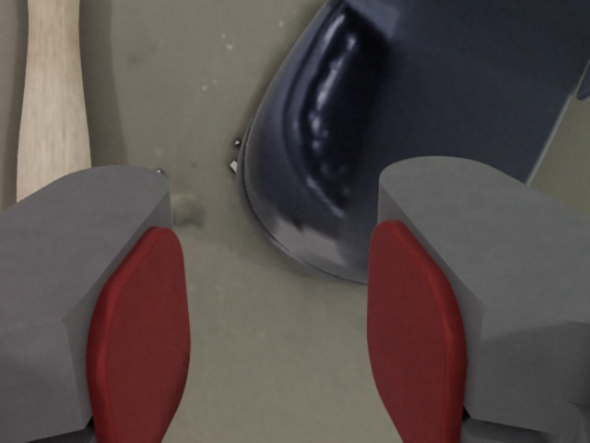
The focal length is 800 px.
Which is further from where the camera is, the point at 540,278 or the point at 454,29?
the point at 454,29

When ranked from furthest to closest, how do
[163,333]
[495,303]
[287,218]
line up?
[287,218]
[163,333]
[495,303]

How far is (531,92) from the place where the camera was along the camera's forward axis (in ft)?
0.745

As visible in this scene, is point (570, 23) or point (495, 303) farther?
point (570, 23)

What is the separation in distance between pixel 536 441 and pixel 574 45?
6.37 inches

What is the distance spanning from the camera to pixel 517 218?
10.9cm

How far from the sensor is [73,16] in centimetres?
24.9

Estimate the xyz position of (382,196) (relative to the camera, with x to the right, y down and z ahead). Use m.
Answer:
(0.013, -0.004, 0.120)

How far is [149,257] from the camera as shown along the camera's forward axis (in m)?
0.106

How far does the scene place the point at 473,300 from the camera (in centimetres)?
9.2

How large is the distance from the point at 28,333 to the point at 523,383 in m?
0.056

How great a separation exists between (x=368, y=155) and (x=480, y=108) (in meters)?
0.035

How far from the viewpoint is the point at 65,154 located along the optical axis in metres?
0.238

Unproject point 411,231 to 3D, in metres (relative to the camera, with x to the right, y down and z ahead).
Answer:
(0.016, 0.001, 0.109)

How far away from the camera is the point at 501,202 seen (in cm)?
11.4

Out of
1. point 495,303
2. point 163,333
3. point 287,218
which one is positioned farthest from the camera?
point 287,218

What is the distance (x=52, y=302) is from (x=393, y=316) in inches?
1.87

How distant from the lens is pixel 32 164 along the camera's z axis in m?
0.236

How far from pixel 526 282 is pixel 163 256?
4.9 cm

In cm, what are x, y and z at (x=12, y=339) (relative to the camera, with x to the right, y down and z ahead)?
(-3.1, 1.3, 8.7)

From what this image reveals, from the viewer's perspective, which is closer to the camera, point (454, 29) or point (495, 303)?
point (495, 303)

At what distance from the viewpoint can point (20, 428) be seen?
3.64 inches

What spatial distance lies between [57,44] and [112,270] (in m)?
0.163
